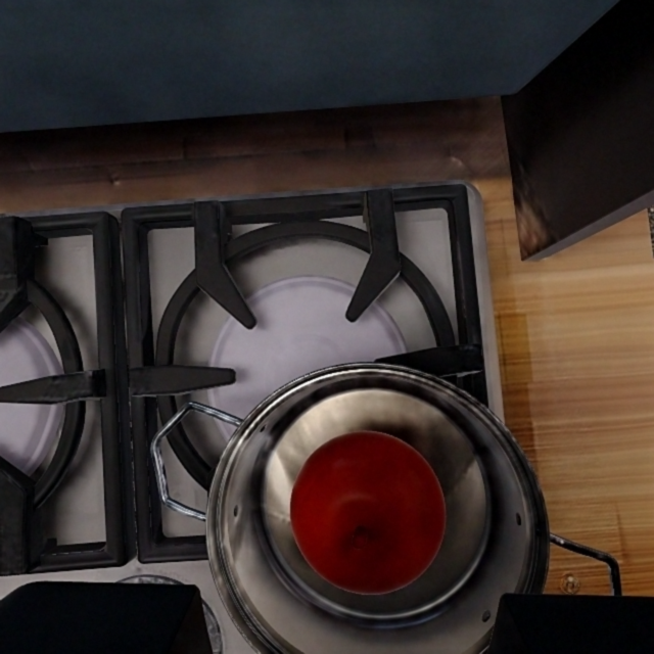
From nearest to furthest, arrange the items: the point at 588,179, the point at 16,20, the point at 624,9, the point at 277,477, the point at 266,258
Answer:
the point at 16,20, the point at 624,9, the point at 588,179, the point at 277,477, the point at 266,258

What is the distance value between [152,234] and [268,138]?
6.5cm

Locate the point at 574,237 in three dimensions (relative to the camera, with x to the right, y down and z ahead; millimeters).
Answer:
(87, -31, 169)

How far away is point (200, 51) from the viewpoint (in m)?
0.117

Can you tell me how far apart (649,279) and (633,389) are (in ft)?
0.155

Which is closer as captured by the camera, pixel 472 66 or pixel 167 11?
pixel 167 11

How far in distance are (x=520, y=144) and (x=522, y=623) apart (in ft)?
0.630

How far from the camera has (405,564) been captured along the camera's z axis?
13.0cm

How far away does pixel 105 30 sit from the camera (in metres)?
0.105

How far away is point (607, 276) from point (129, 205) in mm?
203

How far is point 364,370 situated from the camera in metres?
0.145

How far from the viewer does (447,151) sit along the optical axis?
0.210 meters

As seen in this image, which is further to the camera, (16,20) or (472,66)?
(472,66)

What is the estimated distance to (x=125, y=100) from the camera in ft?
0.467

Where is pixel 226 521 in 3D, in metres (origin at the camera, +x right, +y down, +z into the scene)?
(-0.032, 0.061, 0.152)

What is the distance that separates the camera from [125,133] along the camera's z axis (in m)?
0.212

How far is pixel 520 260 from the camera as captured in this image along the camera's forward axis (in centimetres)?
20.6
